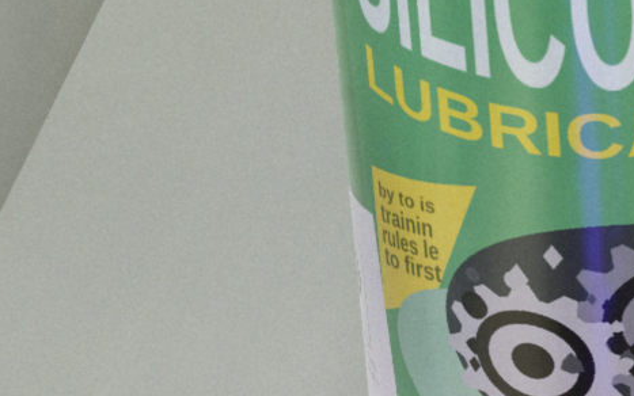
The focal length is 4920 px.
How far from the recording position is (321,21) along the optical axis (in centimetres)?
71.2

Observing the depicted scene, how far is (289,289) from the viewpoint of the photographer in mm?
661

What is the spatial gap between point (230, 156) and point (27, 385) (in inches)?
2.17

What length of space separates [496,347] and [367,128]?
29mm

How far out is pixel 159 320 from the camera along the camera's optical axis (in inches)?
25.92

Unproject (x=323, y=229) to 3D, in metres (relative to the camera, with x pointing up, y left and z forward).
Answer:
(-0.004, -0.001, 0.672)

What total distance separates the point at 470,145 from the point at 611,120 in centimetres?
1.7

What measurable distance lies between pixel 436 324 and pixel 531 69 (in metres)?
0.043

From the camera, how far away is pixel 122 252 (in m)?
0.671

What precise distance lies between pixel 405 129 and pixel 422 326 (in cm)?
2.8

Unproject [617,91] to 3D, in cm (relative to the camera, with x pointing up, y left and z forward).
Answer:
(1.2, -3.3, 53.4)

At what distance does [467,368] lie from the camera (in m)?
0.565

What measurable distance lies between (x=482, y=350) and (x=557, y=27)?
0.049 meters

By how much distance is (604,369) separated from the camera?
0.557 meters

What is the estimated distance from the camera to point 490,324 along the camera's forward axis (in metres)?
0.558

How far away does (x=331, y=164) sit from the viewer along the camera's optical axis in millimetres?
684

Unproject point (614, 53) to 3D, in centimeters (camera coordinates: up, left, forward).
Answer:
(1.6, -3.2, 53.1)

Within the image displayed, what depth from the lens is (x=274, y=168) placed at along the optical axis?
2.244ft
